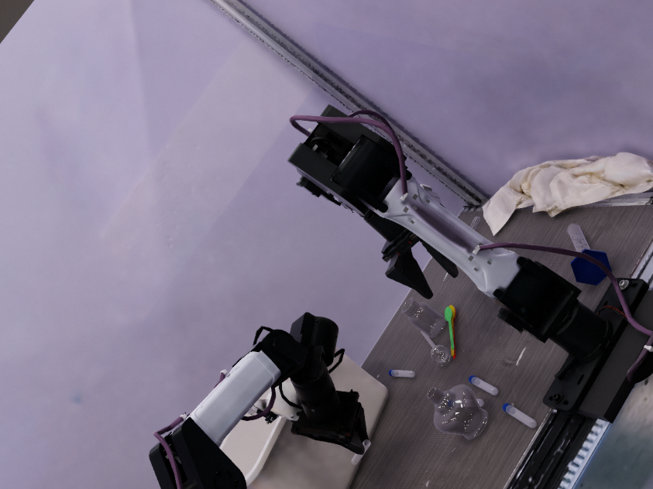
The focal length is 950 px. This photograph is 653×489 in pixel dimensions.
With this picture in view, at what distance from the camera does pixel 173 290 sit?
1872 millimetres

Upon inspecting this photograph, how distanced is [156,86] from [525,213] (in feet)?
2.47

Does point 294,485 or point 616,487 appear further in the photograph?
point 294,485

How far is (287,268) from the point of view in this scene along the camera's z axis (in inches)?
76.40

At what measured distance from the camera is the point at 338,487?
1.62 metres

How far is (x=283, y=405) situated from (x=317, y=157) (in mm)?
485

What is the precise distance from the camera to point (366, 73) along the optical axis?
72.18 inches

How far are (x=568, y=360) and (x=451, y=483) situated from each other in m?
0.28

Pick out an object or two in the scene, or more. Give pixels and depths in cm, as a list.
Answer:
- cream cloth [598,179]: 150.1 cm
- clear glass container [459,402]: 137.3 cm

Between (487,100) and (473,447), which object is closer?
(473,447)

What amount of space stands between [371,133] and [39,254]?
873mm

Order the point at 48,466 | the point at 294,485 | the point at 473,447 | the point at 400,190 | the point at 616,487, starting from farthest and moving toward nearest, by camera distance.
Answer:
the point at 48,466 → the point at 294,485 → the point at 473,447 → the point at 400,190 → the point at 616,487

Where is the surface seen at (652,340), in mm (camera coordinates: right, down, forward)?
(391, 115, 1141)

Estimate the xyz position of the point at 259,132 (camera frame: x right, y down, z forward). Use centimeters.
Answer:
(-13.5, -22.7, 191.9)

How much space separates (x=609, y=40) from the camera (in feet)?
3.99

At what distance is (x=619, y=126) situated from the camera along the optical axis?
1.41 m

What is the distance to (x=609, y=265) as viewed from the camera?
1.36 meters

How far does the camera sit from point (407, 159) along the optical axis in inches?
79.34
